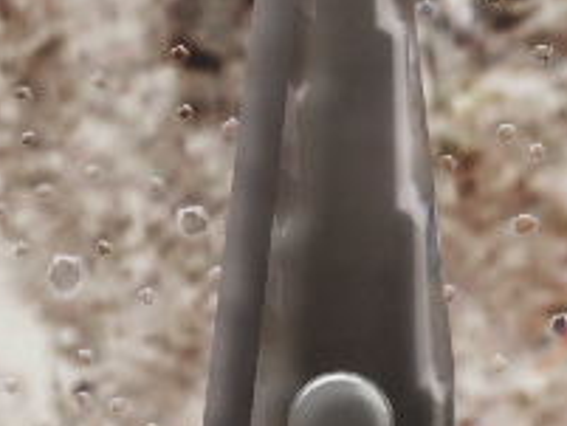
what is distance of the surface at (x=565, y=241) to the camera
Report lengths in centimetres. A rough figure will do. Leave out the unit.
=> 19
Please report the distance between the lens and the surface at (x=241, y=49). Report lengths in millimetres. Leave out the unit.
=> 196
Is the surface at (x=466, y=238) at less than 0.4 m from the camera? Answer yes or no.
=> yes
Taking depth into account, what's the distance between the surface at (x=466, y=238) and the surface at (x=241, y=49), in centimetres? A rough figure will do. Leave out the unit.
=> 3
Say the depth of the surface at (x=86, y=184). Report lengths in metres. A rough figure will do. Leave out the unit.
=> 0.20
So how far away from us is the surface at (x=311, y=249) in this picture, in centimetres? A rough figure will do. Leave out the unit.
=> 11
